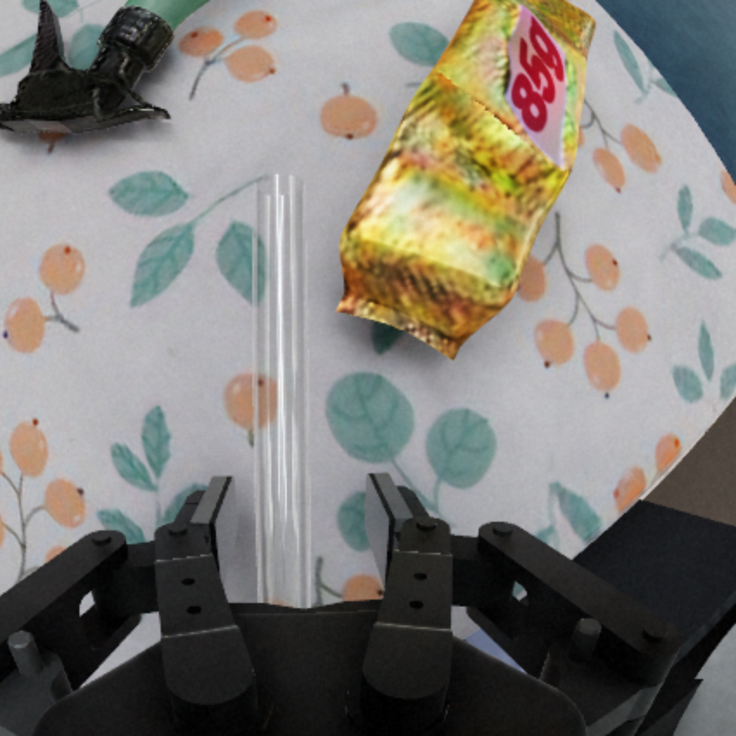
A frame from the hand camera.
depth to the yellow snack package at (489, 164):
14.4 cm.
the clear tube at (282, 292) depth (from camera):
15.6 cm.
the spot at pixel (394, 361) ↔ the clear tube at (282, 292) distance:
5.2 cm.
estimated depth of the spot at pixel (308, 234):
18.0 cm.
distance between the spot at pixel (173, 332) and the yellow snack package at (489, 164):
13.0 cm.
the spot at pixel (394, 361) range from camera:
18.1 cm.
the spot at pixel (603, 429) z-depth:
19.4 cm.
